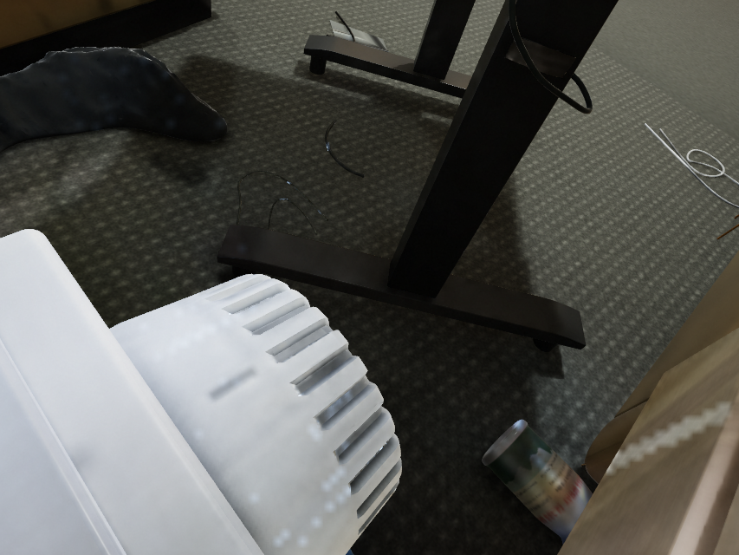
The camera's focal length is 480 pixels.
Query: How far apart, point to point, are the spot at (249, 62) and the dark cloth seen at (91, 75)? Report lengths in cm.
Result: 39.3 cm
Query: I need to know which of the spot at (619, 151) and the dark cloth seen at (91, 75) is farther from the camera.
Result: The spot at (619, 151)
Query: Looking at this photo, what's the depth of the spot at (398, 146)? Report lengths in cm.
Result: 111.2 cm
